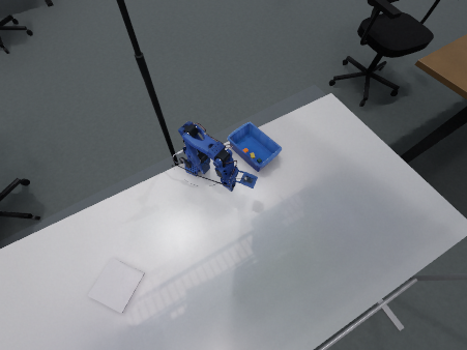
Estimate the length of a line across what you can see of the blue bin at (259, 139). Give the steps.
Actual size ≈ 14.2 cm
Edges: (241, 157), (265, 133)
Size in pixels = √((265 − 241)² + (157 − 133)²) = 34 px
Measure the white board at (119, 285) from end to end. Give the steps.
Actual size ≈ 13.4 cm
Edges: (100, 275), (133, 293)
Size in pixels = √((133 − 100)² + (293 − 275)²) = 38 px
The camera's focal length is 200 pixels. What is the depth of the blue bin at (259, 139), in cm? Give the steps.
Distance from the camera = focal length × actual size ÷ size in pixels = 200 × 14.2 ÷ 34 = 83.5 cm
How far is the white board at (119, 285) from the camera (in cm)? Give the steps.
Distance from the camera = focal length × actual size ÷ size in pixels = 200 × 13.4 ÷ 38 = 70.5 cm
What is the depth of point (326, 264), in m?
0.71
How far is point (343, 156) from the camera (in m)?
0.88
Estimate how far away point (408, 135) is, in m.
1.82
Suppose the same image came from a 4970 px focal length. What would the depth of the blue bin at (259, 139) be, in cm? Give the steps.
Distance from the camera = focal length × actual size ÷ size in pixels = 4970 × 14.2 ÷ 34 = 2075.7 cm
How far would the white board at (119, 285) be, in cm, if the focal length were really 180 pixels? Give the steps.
Distance from the camera = focal length × actual size ÷ size in pixels = 180 × 13.4 ÷ 38 = 63.5 cm
